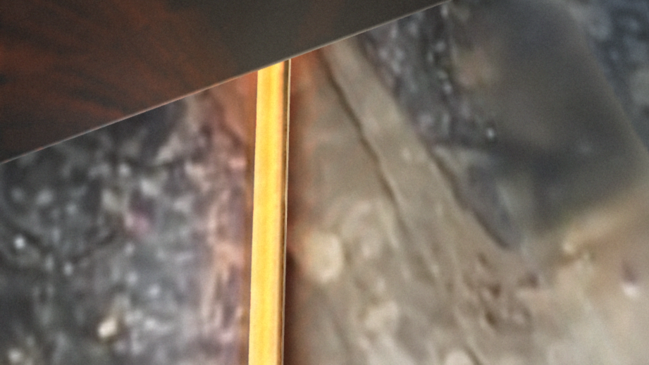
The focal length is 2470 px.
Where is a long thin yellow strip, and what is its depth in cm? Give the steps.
Position in the image: (270, 163)
Edge pixels: (253, 211), (286, 212)
Apparent size = √((286 - 253)² + (212 - 211)²) = 33 px
Physical size ≈ 1.3 cm
Depth = focal length × physical size / apparent size = 2470 × 1.3 / 33 = 97.3 cm
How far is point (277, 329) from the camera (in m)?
0.929
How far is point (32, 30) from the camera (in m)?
0.784
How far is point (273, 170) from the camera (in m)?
0.959
